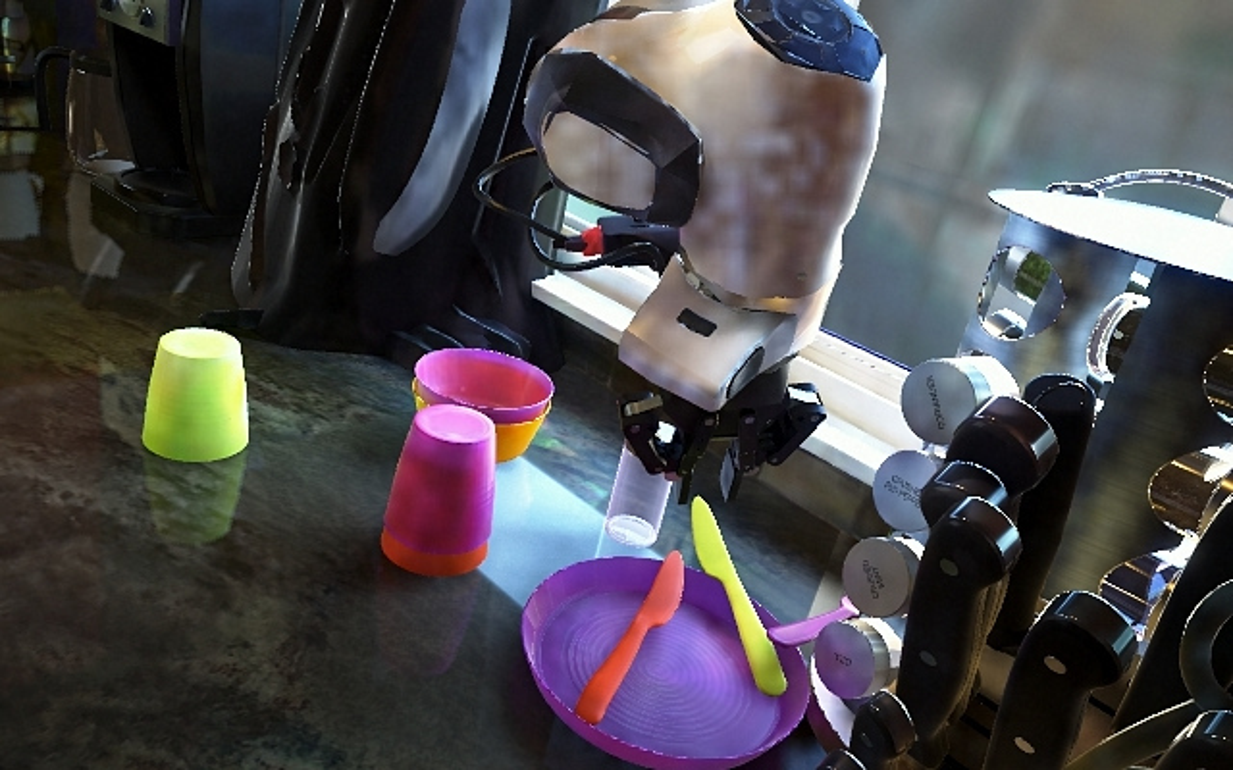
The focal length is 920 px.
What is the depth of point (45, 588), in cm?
54.4
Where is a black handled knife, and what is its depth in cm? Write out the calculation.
Pixel: (1014, 441)
Endpoints: (965, 417), (1040, 480)
Apparent span = sqrt((1040 - 965)^2 + (480 - 417)^2) = 98 px
Real span ≈ 2.4 cm
Depth = focal length * real span / apparent span = 920 * 2.4 / 98 = 22.5 cm
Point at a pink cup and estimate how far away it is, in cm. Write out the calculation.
Pixel: (438, 493)
Endpoints: (430, 554), (466, 408)
Apparent span = sqrt((466 - 430)^2 + (554 - 408)^2) = 150 px
Real span ≈ 10.3 cm
Depth = focal length * real span / apparent span = 920 * 10.3 / 150 = 63.2 cm
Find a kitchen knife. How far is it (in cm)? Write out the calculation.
Pixel: (1056, 684)
Endpoints: (1013, 665), (1084, 710)
Apparent span = sqrt((1084 - 1013)^2 + (710 - 665)^2) = 84 px
Real span ≈ 2.0 cm
Depth = focal length * real span / apparent span = 920 * 2.0 / 84 = 21.9 cm
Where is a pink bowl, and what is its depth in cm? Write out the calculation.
Pixel: (472, 370)
Endpoints: (416, 364), (547, 403)
Apparent span = sqrt((547 - 416)^2 + (403 - 364)^2) = 137 px
Real span ≈ 11.8 cm
Depth = focal length * real span / apparent span = 920 * 11.8 / 137 = 79.2 cm
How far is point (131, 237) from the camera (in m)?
1.086
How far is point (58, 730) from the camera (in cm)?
45.8
